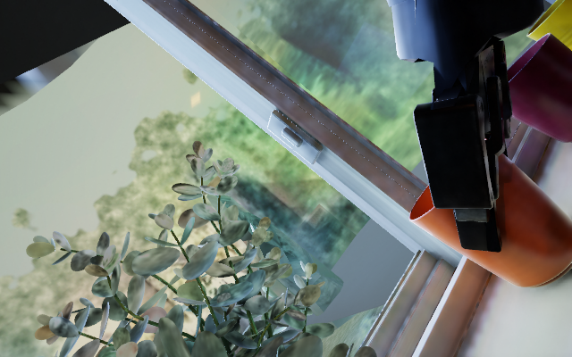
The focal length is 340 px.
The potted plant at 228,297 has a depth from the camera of 156 mm.
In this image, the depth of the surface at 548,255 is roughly 207 mm.
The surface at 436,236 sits 237 mm from the camera.
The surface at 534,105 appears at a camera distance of 309 mm.
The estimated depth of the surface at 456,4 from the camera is 163 mm.
